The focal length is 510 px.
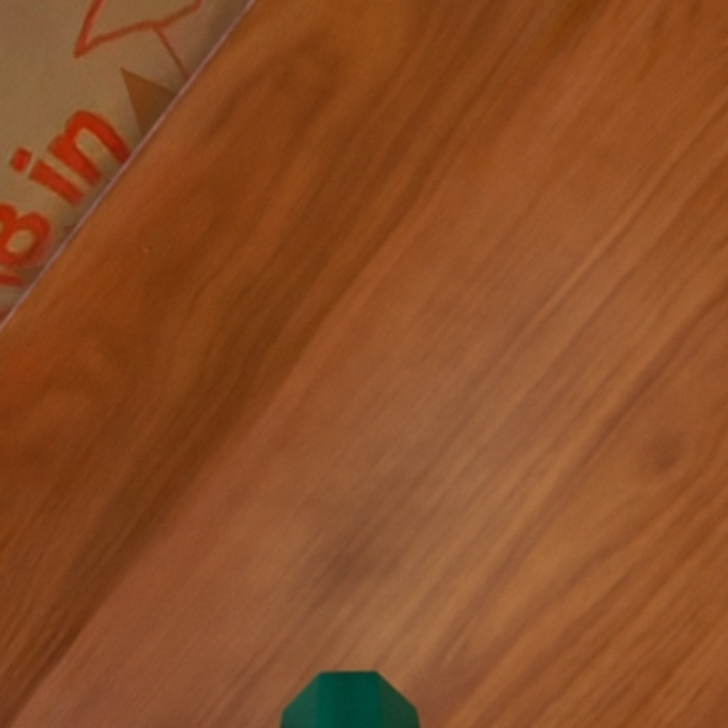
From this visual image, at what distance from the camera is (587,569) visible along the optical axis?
0.198 metres

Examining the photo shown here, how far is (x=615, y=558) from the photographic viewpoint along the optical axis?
0.651 ft

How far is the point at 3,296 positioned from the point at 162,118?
0.095 m

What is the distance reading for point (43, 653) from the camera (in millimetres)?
184

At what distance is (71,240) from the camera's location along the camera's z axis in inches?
6.86

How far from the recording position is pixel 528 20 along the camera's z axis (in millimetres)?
181

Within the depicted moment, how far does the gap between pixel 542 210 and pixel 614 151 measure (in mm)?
33

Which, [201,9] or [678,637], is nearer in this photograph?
[201,9]

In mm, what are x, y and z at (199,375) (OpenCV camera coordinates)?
(-60, 4, 181)

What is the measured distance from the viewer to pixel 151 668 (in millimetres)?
188

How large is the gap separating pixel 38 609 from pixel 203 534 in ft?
0.224

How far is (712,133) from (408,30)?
11.5 centimetres

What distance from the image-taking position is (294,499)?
0.187 m

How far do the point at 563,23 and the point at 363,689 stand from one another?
222 millimetres

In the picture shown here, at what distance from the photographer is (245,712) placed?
0.192 metres

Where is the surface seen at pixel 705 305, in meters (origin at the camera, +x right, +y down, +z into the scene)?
(0.123, -0.021, 0.194)

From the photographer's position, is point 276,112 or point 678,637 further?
point 678,637

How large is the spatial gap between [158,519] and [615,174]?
0.209 m

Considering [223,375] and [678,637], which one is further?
[678,637]

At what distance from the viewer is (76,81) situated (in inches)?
6.21

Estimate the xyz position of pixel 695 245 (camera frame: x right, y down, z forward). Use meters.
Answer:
(0.119, -0.043, 0.192)
